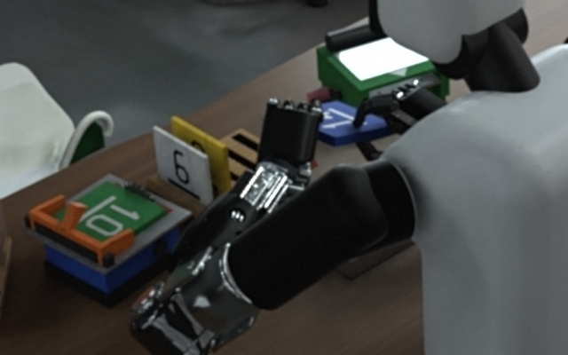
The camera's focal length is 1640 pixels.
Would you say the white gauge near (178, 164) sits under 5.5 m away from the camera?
yes

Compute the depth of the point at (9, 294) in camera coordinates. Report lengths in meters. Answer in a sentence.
In camera coordinates, the point at (9, 294) has a depth of 2.14 m.

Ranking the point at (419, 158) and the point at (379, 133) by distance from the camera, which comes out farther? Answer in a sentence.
Given the point at (419, 158) and the point at (379, 133), the farther one from the lens is the point at (379, 133).

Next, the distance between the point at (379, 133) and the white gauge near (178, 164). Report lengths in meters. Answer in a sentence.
The white gauge near (178, 164) lies at a distance from the point at (379, 133) of about 0.29 m.

